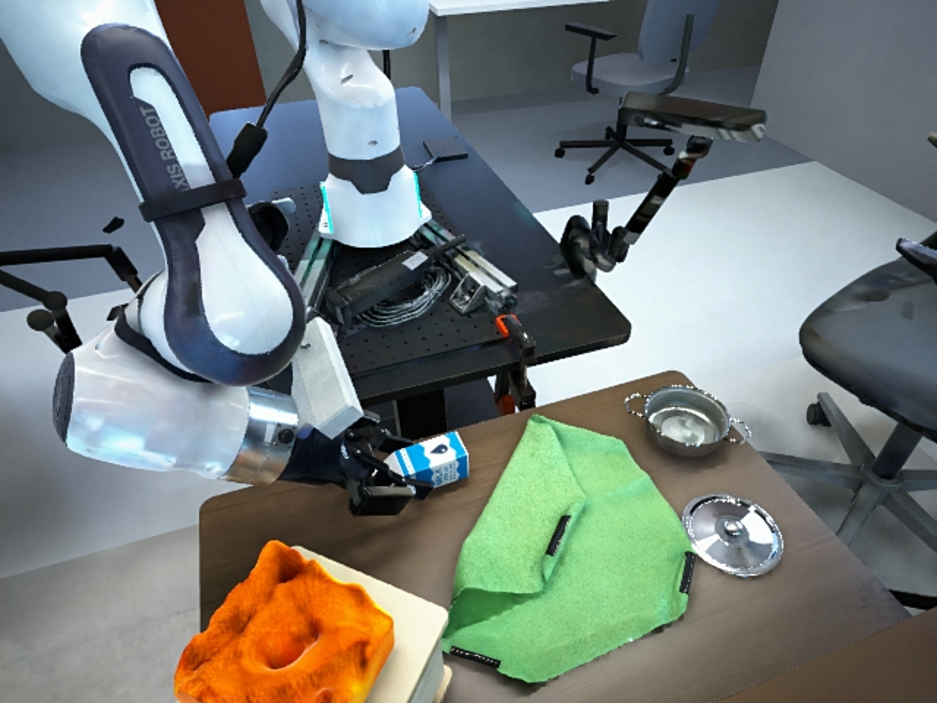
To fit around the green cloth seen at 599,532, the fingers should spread 21.6 centimetres.
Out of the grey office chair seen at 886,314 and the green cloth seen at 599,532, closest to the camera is the green cloth.
